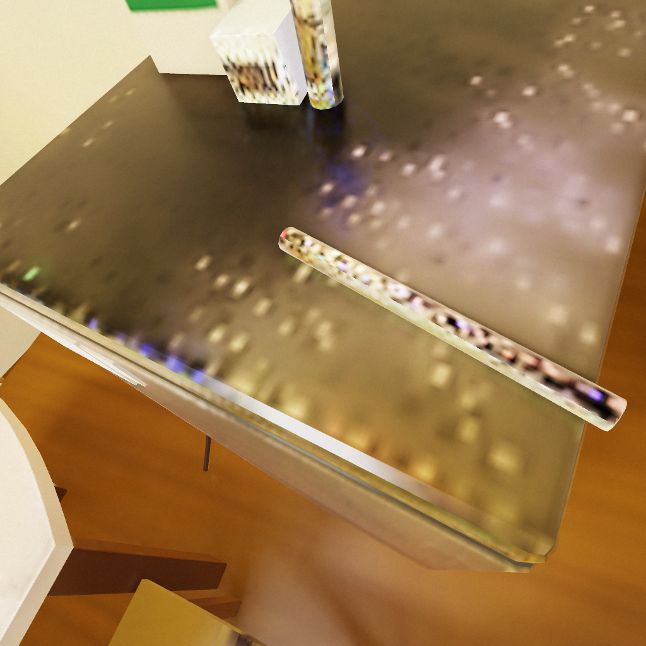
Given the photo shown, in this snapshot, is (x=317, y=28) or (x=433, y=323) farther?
(x=317, y=28)

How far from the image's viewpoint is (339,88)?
0.213m

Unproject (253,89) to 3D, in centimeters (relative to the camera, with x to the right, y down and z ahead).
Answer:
(-3.7, -12.4, 22.5)

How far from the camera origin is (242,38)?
20.3 centimetres

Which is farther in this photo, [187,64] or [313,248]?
[187,64]

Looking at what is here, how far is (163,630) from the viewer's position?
660 mm

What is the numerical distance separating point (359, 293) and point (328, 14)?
0.424ft

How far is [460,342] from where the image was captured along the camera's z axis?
129mm

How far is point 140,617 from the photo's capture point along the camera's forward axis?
67.4 centimetres

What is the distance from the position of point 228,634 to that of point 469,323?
0.722 meters

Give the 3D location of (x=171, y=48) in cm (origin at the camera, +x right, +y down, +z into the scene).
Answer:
(-9.0, -16.3, 25.1)

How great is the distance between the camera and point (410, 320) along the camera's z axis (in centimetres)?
13.9

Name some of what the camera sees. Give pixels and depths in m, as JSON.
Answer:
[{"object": "narrow multicoloured container", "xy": [315, 68], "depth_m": 0.200}, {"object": "long thin mottled stick", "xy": [319, 255], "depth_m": 0.154}]

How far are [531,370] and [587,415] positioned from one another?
0.018m

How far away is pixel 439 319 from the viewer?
132 mm

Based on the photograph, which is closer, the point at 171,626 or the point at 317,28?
the point at 317,28

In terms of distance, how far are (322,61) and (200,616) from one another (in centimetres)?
76.8

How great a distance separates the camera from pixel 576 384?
0.114 metres
